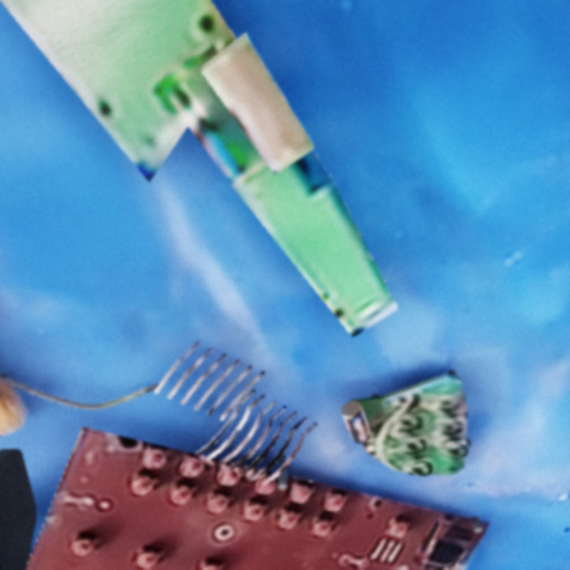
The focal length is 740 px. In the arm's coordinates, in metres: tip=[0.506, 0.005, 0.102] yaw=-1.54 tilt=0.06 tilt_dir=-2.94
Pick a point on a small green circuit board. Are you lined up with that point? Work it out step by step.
Small green circuit board: at (418, 431)
Spot straight below the gripper: (299, 199)
Gap right in the picture ≈ 0.039 m
Gap up in the picture ≈ -0.092 m
Picture right, in the arm's axes = (cos(yaw), sin(yaw)) = (cos(-1.54), sin(-1.54)) = (0.031, -1.000)
Picture up, in the arm's axes = (-sin(yaw), cos(yaw)) = (1.000, 0.031)
Move = gap right · picture right + gap up · picture up = 0.039 · (0.031, -1.000) + (-0.092) · (1.000, 0.031) = (-0.091, -0.042) m
Goal = tip + move = (0.506, 0.005) + (-0.091, -0.042) = (0.415, -0.037) m
Distance to move = √((-0.091)² + (-0.042)²) = 0.100 m
Lined up (within 0.02 m)? 0.100 ≥ 0.02, so no
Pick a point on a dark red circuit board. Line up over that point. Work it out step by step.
Dark red circuit board: at (164, 528)
Spot straight below the gripper: (299, 199)
Gap right in the picture ≈ -0.049 m
Gap up in the picture ≈ -0.121 m
Picture right, in the arm's axes = (cos(yaw), sin(yaw)) = (cos(-1.54), sin(-1.54)) = (0.031, -1.000)
Picture up, in the arm's axes = (-sin(yaw), cos(yaw)) = (1.000, 0.031)
Move = gap right · picture right + gap up · picture up = -0.049 · (0.031, -1.000) + (-0.121) · (1.000, 0.031) = (-0.123, 0.045) m
Goal = tip + move = (0.506, 0.005) + (-0.123, 0.045) = (0.383, 0.050) m
Distance to move = √((-0.123)² + 0.045²) = 0.131 m
Lined up already (within 0.02 m)? 0.131 ≥ 0.02, so no
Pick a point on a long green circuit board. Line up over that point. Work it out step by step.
Long green circuit board: at (236, 111)
Spot straight below the gripper: (299, 199)
Gap right in the picture ≈ -0.013 m
Gap up in the picture ≈ 0.028 m
Picture right, in the arm's axes = (cos(yaw), sin(yaw)) = (cos(-1.54), sin(-1.54)) = (0.031, -1.000)
Picture up, in the arm's axes = (-sin(yaw), cos(yaw)) = (1.000, 0.031)
Move = gap right · picture right + gap up · picture up = -0.013 · (0.031, -1.000) + 0.028 · (1.000, 0.031) = (0.028, 0.014) m
Goal = tip + move = (0.506, 0.005) + (0.028, 0.014) = (0.534, 0.019) m
Distance to move = √(0.028² + 0.014²) = 0.031 m
Lined up already (within 0.02 m)? 0.031 ≥ 0.02, so no
